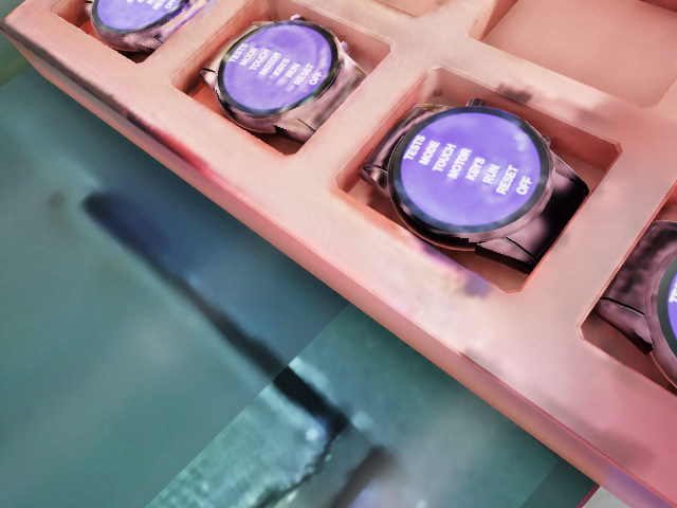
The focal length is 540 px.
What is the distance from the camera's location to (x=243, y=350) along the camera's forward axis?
0.500ft

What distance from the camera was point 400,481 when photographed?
0.13 metres

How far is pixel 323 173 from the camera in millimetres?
144

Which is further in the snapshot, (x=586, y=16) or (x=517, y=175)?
(x=586, y=16)

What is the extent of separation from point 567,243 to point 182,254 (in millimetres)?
113

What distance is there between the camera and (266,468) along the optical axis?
13.7 centimetres

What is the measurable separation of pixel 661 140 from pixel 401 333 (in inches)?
3.10

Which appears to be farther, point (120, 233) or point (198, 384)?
point (120, 233)

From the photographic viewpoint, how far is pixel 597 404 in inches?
4.19

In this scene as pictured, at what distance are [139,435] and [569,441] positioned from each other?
0.11 meters

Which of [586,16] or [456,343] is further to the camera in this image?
[586,16]

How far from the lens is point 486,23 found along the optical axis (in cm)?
16.5

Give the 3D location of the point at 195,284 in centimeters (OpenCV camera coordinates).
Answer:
(-4.4, 0.9, 16.5)

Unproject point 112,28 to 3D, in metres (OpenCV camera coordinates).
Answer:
(-0.080, -0.080, 0.189)

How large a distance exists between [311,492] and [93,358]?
0.08 metres

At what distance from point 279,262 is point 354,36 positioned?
0.07 meters

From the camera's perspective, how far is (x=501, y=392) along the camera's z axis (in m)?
0.12

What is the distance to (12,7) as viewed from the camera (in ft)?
0.86

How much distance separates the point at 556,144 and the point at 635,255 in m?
0.04

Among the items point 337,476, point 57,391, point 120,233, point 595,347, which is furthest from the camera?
point 120,233

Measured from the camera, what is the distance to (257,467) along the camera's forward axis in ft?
0.45

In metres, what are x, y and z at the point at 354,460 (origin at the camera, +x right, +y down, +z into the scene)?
(0.004, 0.052, 0.134)

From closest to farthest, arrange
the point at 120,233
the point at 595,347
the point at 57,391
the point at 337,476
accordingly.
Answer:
the point at 595,347 → the point at 337,476 → the point at 57,391 → the point at 120,233
